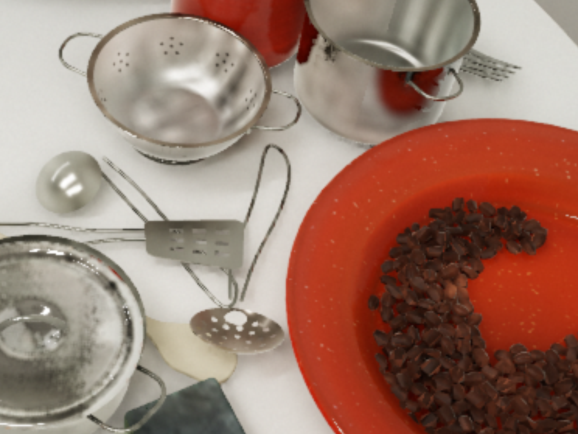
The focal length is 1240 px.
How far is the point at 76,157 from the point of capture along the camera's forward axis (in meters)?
0.636

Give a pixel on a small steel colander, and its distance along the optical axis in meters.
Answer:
(131, 75), 0.684 meters

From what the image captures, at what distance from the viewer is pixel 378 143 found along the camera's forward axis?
2.270 feet

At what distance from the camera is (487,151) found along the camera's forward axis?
2.238 ft

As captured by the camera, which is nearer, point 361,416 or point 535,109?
point 361,416

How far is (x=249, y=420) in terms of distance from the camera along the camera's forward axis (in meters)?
0.580

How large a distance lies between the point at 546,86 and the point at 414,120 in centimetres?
11.1

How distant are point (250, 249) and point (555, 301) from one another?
159mm

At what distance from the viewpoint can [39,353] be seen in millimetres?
534

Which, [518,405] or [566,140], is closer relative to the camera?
[518,405]

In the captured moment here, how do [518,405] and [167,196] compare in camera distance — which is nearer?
[518,405]

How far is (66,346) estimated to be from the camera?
538 mm

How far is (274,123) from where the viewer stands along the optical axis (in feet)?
2.290

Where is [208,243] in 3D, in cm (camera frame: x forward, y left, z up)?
(63.1, 4.1, -1.3)

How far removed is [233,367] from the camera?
23.30 inches

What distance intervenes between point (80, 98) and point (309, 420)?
0.230 meters

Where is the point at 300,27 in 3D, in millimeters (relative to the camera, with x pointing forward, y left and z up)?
(708, -7, 108)

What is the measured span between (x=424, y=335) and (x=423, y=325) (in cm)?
1.4
